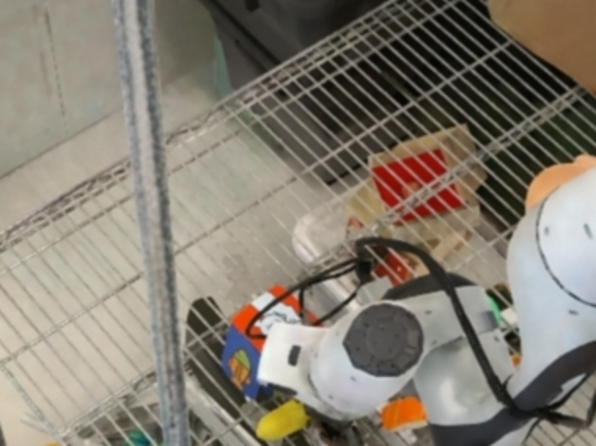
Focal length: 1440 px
[request] Can you tell me whether the cardboard box located at (588, 29) or the yellow maize cob located at (286, 416) is closer to the camera?
[reply] the yellow maize cob
[request] Give the depth of pixel (452, 399) relative to the camera. No need to be exact.
[reply] 4 ft
[request] Is it pixel (346, 333) or pixel (467, 62) that's farther from the camera?
[reply] pixel (467, 62)
[request] Where along the depth axis is pixel (313, 343), counting from the camera? No need to be exact.
[reply] 5 ft
[request] What's the z-distance of pixel (579, 124) from the camera? No need to be exact.
[reply] 8 ft
